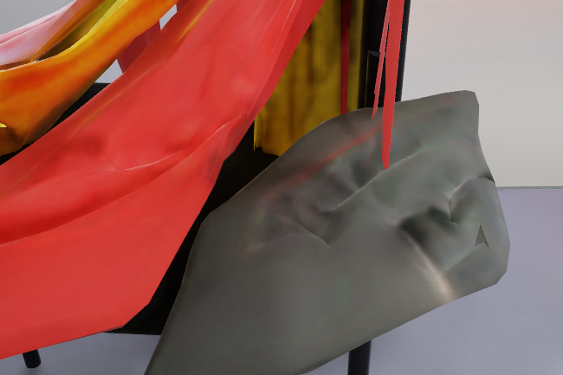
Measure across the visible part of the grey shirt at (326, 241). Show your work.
True span: about 24.6 cm
Opposite edges: (168, 317), (488, 165)
Span in pixels = sqrt((488 - 168)^2 + (317 - 165)^2) = 354 px
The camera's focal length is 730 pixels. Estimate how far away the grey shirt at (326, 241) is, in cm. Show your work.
Distance = focal length * true span / span in pixels = 730 * 24.6 / 354 = 50.7 cm
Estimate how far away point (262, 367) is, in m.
0.451
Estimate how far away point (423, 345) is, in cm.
110.4
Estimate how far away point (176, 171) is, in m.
0.481
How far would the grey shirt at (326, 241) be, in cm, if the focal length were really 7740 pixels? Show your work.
Distance = focal length * true span / span in pixels = 7740 * 24.6 / 354 = 537.9 cm
